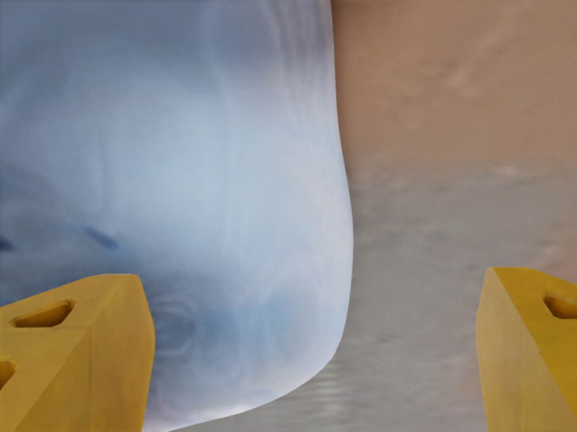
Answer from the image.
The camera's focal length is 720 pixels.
Is the spot at (x=161, y=235) right of the gripper or left of it? -> left
Distance of the spot at (x=149, y=79) from the gripper fingertips in centimeters? No need to be exact. Just the number. -> 5
Straight-line distance, gripper fingertips to the spot at (x=178, y=39) in centimeters? No need to be exact. Just the number. -> 5
How far to go forward till I'm level with the spot at (x=161, y=235) in centimeters? No need to be exact. Just the number. -> 4
